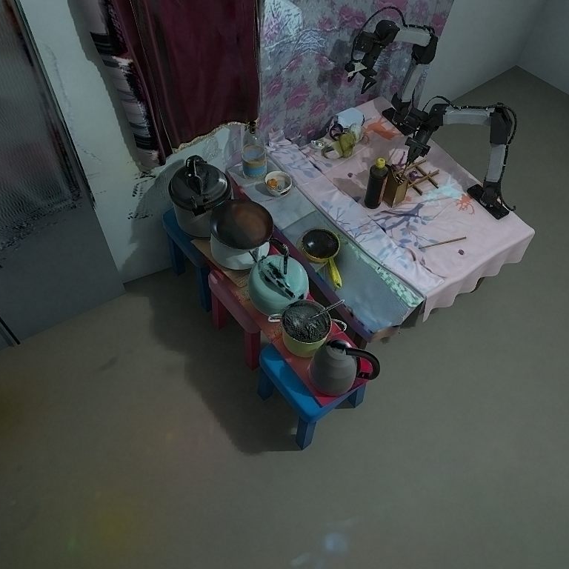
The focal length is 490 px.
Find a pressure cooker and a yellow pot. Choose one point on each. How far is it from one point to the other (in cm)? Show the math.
Pressure cooker: pixel (207, 190), depth ≈ 191.8 cm
Yellow pot: pixel (309, 321), depth ≈ 172.4 cm
Gap in the image plane ≈ 62.8 cm
Depth gap = 191.8 - 172.4 = 19.4 cm
Total distance = sqrt(gap in the image plane^2 + depth gap^2) = sqrt(62.8^2 + 19.4^2) = 65.7 cm
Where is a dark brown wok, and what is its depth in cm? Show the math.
Position in the image: (243, 220)
Edges: (208, 224), (274, 224)
Size in pixels = 274 - 208 = 66 px
Actual size ≈ 25.4 cm
Distance from the camera = focal length * actual size / size in pixels = 490 * 25.4 / 66 = 188.6 cm
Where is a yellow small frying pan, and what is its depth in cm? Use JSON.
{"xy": [318, 244], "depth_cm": 204.7}
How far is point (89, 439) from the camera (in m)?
2.059
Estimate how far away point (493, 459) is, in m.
2.072
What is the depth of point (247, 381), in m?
2.229
